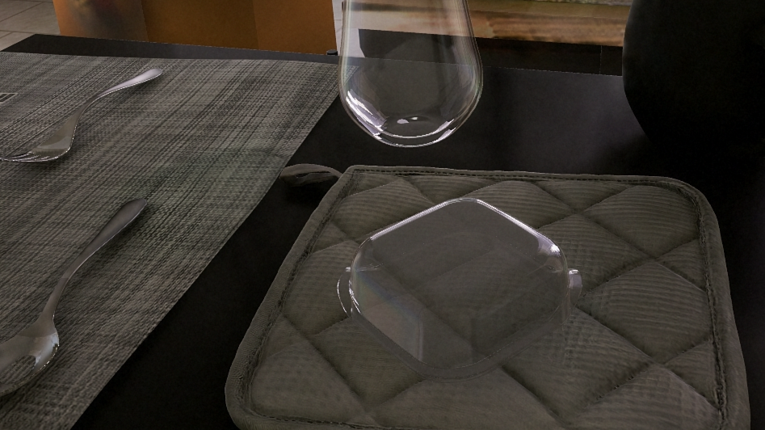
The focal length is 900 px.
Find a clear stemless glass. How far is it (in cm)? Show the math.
Position in the image: (389, 25)
Edge pixels: (340, 50), (478, 50)
Size in pixels = 478 - 340 = 138 px
True size: about 8.3 cm
Depth = focal length * true size / size in pixels = 900 * 8.3 / 138 = 54.1 cm
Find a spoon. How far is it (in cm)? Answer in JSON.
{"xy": [39, 339], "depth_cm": 39.5}
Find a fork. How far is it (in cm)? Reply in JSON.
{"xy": [57, 145], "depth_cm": 57.1}
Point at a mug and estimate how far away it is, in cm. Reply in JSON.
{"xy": [744, 42], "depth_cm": 48.3}
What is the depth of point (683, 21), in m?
0.489
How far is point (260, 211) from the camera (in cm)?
50.0
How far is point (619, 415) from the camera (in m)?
0.337
